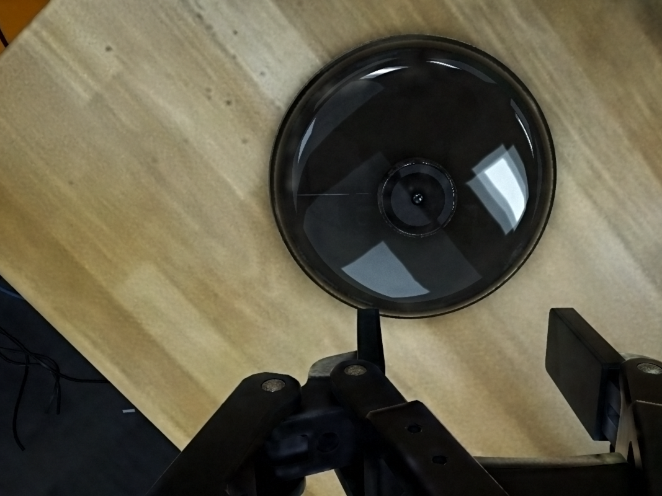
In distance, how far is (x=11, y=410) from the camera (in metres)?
1.184

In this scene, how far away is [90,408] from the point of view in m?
1.170

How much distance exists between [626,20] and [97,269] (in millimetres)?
255

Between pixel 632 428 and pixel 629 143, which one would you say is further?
pixel 629 143

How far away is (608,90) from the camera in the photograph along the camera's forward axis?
0.217 metres

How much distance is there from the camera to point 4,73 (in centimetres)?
23.1

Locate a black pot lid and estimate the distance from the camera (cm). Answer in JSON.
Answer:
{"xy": [438, 183], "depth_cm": 20.0}

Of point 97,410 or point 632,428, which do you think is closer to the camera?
point 632,428

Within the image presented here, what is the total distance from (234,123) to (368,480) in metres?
0.170

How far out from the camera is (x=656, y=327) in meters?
0.244

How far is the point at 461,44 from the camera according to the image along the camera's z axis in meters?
0.211

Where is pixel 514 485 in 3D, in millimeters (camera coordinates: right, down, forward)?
(31, 40, 88)

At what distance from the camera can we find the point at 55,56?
0.227 metres

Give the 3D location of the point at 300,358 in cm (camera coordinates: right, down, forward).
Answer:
(-1.5, 5.4, 25.9)

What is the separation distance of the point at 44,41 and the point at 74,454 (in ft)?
3.989

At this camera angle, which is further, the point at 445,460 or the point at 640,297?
the point at 640,297

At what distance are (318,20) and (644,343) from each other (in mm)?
209

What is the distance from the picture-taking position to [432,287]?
228 millimetres
